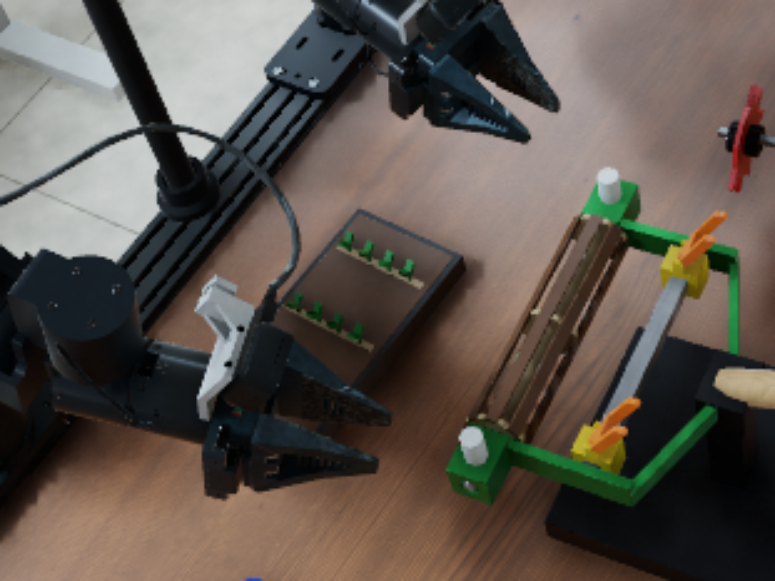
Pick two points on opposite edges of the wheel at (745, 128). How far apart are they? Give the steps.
Actual span ≈ 8.2 cm
Edges: (737, 191), (752, 84)
Span in pixels = √((752 − 737)² + (191 − 84)²) = 108 px
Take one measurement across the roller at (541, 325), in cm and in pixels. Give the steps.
Actual span ≈ 4.3 cm
Edges: (520, 315), (580, 345)
Span in pixels = √((580 − 520)² + (345 − 315)²) = 67 px
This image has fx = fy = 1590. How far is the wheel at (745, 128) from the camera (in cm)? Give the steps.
Depth = focal length × actual span ÷ span in pixels = 1590 × 8.2 ÷ 108 = 120.7 cm
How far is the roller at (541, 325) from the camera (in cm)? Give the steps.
Depth = focal length × actual span ÷ span in pixels = 1590 × 4.3 ÷ 67 = 102.0 cm
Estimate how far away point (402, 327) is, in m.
1.201
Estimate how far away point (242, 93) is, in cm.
250.1
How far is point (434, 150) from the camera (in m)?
1.334
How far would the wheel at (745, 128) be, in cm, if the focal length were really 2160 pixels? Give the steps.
Depth = focal length × actual span ÷ span in pixels = 2160 × 8.2 ÷ 108 = 164.0 cm
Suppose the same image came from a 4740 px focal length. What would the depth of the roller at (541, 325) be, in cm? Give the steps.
Depth = focal length × actual span ÷ span in pixels = 4740 × 4.3 ÷ 67 = 304.2 cm
